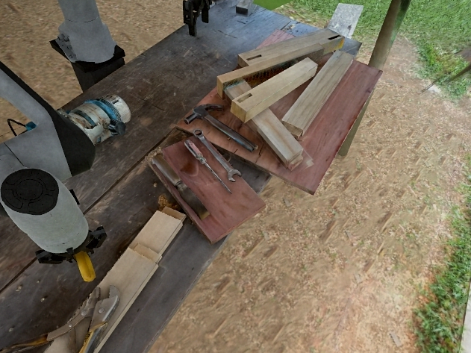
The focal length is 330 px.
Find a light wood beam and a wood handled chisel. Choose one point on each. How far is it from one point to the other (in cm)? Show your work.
Light wood beam: pixel (259, 124), depth ≈ 109.9 cm
Wood handled chisel: pixel (157, 153), depth ≈ 95.2 cm
Offset in the image plane ≈ 30.6 cm
Depth offset = 109.9 - 95.2 = 14.7 cm
Straight-line distance = √(offset in the image plane² + depth offset²) = √(30.6² + 14.7²) = 33.9 cm
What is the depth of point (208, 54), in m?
1.376
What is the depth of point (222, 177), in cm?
98.9
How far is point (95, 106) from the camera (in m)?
0.967
